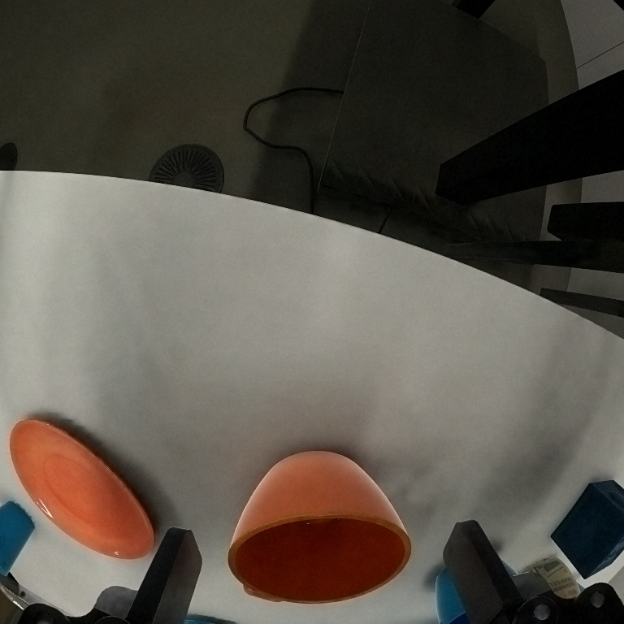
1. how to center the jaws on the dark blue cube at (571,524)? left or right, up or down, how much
Right: 19.3cm, then down: 8.9cm
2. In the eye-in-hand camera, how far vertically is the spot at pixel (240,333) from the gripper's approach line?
Up: 6.4cm
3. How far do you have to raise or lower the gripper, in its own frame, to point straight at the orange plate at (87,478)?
Down: 1.2cm
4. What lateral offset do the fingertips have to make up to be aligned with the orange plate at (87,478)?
Left: 11.4cm
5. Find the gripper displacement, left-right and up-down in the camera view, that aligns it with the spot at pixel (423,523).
Right: 5.4cm, then down: 3.9cm
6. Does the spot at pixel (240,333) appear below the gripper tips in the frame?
No
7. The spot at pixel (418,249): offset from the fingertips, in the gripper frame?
Right: 3.2cm, then up: 9.2cm, then forward: 2.5cm
